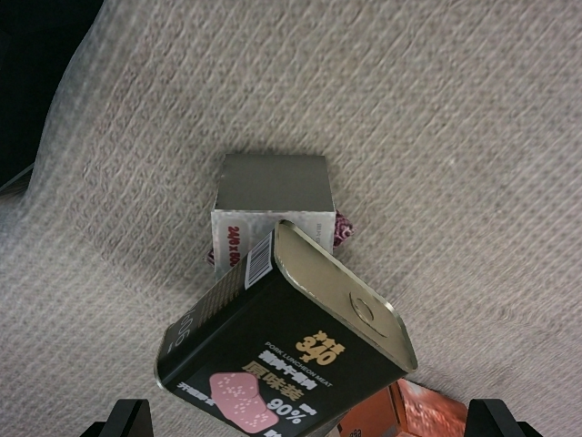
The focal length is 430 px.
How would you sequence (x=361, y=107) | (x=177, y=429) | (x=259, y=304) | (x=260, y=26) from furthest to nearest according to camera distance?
1. (x=177, y=429)
2. (x=361, y=107)
3. (x=260, y=26)
4. (x=259, y=304)

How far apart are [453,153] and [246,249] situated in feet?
0.461

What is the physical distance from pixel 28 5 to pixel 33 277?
7.02 inches

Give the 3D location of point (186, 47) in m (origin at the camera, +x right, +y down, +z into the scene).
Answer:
(-0.056, -0.091, 0.230)

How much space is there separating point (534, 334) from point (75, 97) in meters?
0.361

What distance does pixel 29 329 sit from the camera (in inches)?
12.71

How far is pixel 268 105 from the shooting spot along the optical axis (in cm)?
24.6

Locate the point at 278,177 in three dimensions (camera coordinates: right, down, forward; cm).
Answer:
(-0.7, -2.2, 23.7)

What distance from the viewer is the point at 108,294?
0.308 meters

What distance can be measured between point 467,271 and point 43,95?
1.095 ft

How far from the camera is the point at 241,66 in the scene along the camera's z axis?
23.5cm

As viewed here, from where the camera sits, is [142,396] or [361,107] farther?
[142,396]

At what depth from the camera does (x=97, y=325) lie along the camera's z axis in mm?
322

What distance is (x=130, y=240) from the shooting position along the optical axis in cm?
28.8

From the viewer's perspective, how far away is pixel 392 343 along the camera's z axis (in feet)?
0.696

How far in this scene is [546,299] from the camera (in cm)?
32.1

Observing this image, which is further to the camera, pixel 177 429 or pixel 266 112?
pixel 177 429

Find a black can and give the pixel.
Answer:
[249, 365]
